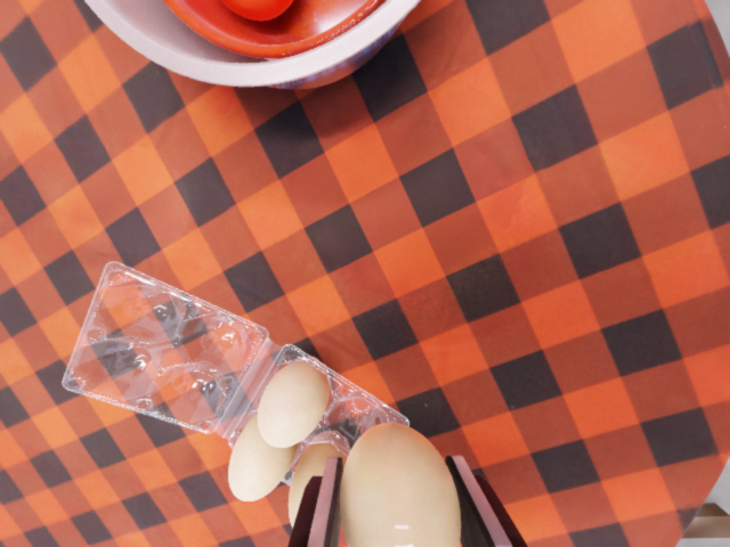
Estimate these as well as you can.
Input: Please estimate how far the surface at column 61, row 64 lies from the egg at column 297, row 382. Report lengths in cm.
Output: Best guess: 31.0 cm.
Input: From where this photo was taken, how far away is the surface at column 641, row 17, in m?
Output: That's 0.139 m.
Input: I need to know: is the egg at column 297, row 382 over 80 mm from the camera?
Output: yes
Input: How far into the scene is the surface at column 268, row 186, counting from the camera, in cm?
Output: The surface at column 268, row 186 sits about 18.0 cm away.
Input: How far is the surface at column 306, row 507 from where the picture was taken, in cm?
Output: Somewhere near 8.1 cm.
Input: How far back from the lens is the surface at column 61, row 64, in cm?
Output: Looks like 18.5 cm.
